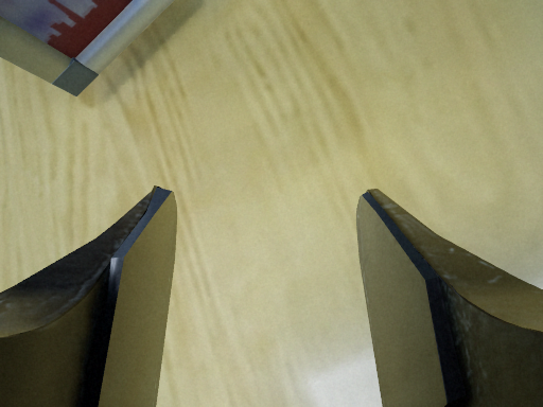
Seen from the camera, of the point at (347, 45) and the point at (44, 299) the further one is the point at (347, 45).
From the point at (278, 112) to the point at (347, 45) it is 47 mm.
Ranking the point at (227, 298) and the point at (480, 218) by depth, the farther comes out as the point at (227, 298).
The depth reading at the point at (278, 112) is 279 mm.
